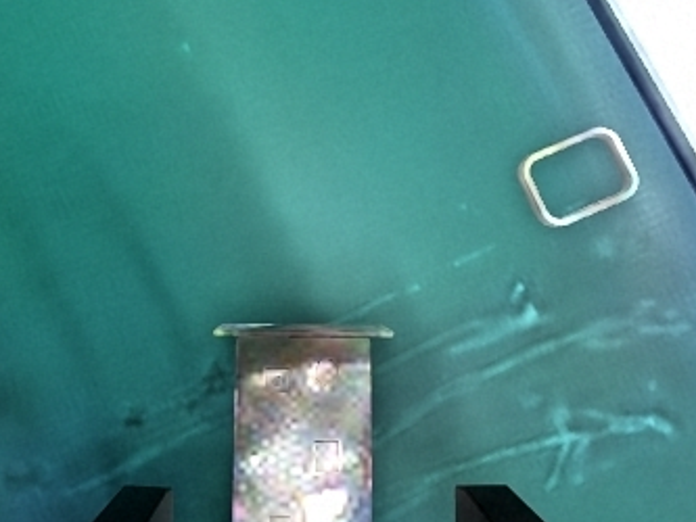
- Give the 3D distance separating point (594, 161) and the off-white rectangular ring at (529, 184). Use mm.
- Straight line: 23 mm.
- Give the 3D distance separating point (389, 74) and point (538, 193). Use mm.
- Straight line: 54 mm.
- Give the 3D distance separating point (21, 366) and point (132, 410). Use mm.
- Straight line: 33 mm.
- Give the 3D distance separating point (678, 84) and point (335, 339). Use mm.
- Straight line: 116 mm.
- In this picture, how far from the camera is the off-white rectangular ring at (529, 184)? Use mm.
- Somewhere near 114 mm.
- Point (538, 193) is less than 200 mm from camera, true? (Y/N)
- Y
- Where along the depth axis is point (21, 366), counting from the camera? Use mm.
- Somewhere near 96 mm.
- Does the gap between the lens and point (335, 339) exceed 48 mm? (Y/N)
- Y
